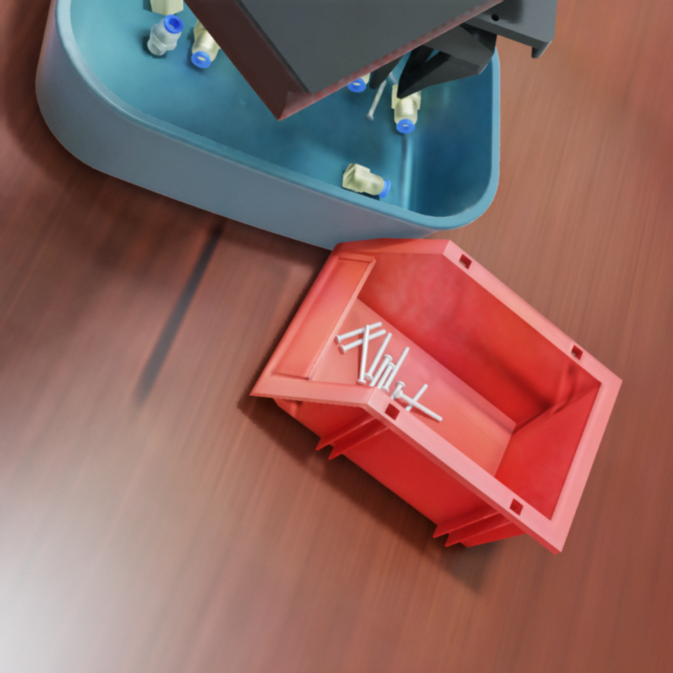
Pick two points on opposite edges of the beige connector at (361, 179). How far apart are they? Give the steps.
True span ≈ 2.6 cm
Opposite edges: (344, 173), (389, 190)
Apparent span = sqrt((389 - 344)^2 + (190 - 173)^2) = 48 px
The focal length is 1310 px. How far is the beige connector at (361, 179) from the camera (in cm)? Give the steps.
Depth = focal length * true span / apparent span = 1310 * 2.6 / 48 = 71.0 cm
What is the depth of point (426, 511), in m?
0.66
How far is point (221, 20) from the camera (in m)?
0.27
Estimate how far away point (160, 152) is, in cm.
60.9
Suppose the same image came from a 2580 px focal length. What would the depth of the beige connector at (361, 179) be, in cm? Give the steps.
Depth = focal length * true span / apparent span = 2580 * 2.6 / 48 = 139.8 cm
